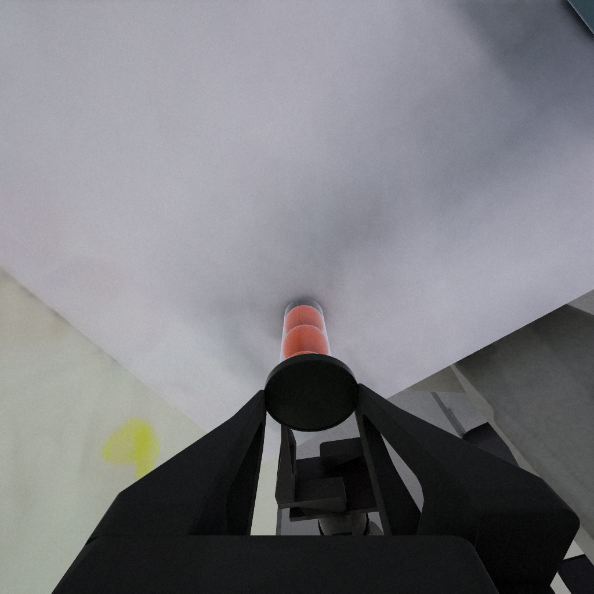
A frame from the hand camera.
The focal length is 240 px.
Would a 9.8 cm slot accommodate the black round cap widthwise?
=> Yes.
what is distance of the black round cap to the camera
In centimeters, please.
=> 12 cm.
